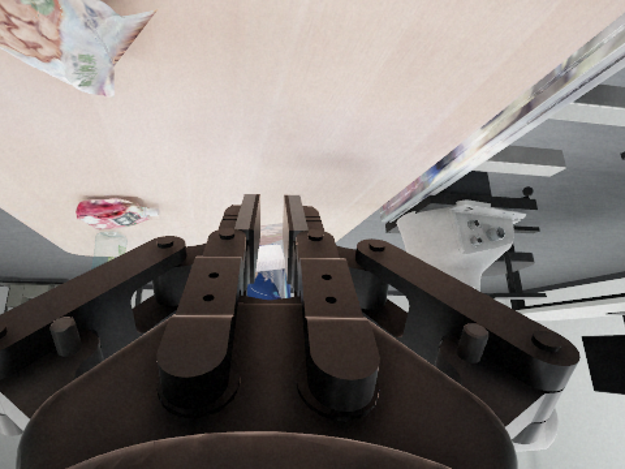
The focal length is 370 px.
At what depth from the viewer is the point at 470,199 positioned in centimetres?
67.2

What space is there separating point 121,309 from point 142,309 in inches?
0.76

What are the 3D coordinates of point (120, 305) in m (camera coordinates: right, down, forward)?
(-0.050, 0.018, 0.092)

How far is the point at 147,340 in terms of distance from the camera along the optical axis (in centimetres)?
7.5

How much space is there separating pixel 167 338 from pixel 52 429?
0.02m

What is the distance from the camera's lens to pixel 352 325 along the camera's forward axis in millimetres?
72

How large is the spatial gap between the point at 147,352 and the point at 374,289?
6.8 centimetres

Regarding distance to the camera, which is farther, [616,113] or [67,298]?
[616,113]

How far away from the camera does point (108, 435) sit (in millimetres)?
56

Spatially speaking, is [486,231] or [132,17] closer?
[132,17]

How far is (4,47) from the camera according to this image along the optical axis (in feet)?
0.82

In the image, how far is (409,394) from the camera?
0.07 meters

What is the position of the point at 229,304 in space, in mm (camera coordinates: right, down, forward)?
(-18, 15, 79)

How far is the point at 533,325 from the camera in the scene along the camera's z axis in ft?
0.29

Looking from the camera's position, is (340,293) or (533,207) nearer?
(340,293)

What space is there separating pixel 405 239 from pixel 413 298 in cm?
64.2

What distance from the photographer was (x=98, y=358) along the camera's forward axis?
8.1cm

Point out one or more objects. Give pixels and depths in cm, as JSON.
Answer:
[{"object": "red jelly drink pouch", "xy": [119, 209], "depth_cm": 60.1}]
